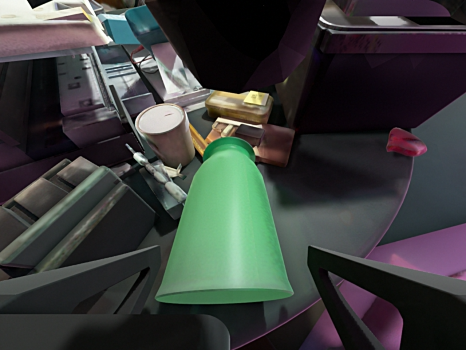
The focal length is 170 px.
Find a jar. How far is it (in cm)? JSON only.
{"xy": [174, 153], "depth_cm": 19.7}
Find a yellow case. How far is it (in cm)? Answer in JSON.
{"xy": [257, 105], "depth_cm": 26.2}
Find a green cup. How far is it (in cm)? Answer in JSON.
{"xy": [210, 238], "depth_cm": 8.8}
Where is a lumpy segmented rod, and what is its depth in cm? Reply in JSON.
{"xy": [180, 193], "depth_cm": 16.0}
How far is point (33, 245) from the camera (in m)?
0.090
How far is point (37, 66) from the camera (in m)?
0.265
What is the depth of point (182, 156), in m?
0.207
